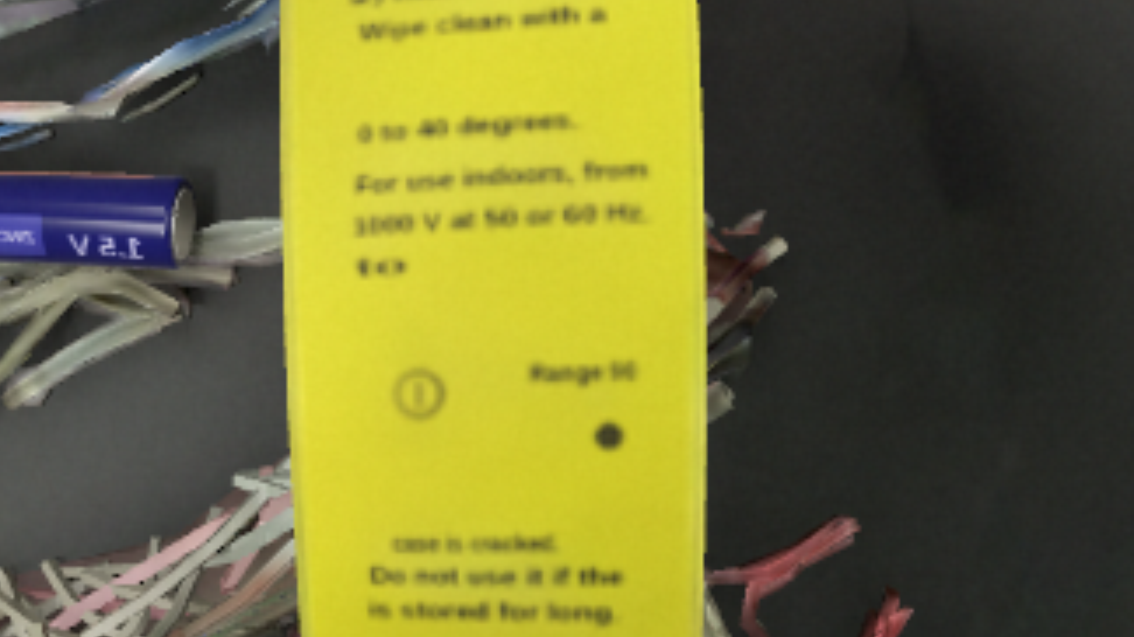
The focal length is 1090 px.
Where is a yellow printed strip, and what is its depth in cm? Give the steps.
Position in the image: (540, 113)
Endpoints: (287, 402), (706, 393)
Apparent size = √((706 - 287)² + (402 - 393)²) = 419 px
Physical size ≈ 3.1 cm
Distance = focal length · physical size / apparent size = 1090 · 3.1 / 419 = 8.1 cm
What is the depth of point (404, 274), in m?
0.079
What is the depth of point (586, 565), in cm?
8.0
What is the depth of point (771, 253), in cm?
11.8
